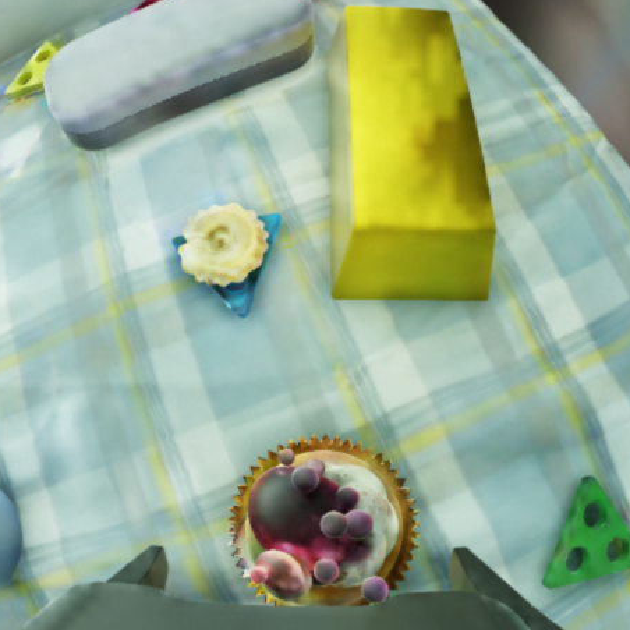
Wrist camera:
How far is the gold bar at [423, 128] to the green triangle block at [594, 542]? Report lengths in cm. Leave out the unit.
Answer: 19.7
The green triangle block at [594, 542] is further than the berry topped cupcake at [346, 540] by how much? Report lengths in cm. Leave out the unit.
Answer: 4.1
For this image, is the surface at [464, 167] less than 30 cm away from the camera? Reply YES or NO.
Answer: YES
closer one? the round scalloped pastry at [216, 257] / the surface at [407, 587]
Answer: surface at [407, 587]
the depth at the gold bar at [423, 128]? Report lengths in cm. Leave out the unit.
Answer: 20.7
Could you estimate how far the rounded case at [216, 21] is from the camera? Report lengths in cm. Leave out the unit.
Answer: 24.4
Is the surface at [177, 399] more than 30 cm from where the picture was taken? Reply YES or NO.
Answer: NO
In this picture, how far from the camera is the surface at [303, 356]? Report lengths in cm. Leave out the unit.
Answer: 22.0
